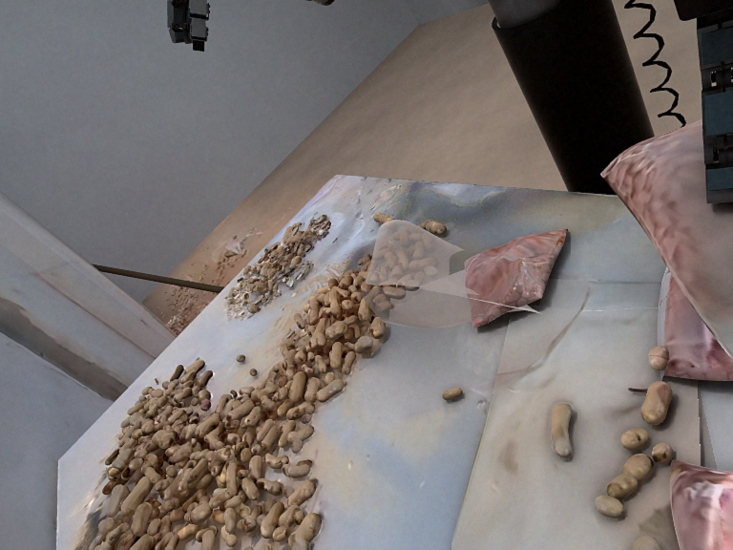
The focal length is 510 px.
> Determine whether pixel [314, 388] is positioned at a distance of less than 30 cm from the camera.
No
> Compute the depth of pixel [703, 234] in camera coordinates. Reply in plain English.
The estimated depth of pixel [703, 234] from the camera is 37.9 cm.
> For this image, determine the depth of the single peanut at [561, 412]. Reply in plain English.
The single peanut at [561, 412] is at a depth of 42.9 cm.
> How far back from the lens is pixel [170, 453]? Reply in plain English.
The depth at pixel [170, 453] is 68.2 cm.
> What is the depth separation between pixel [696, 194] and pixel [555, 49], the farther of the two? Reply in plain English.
Pixel [555, 49] is farther from the camera than pixel [696, 194] by 31.4 cm.
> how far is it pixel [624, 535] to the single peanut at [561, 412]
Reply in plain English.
The 3D distance between pixel [624, 535] and the single peanut at [561, 412] comes to 10.1 cm.
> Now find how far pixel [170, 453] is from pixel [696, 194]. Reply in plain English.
Pixel [696, 194] and pixel [170, 453] are 66.4 cm apart.
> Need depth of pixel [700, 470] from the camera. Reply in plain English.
The camera sees pixel [700, 470] at a depth of 34.3 cm.
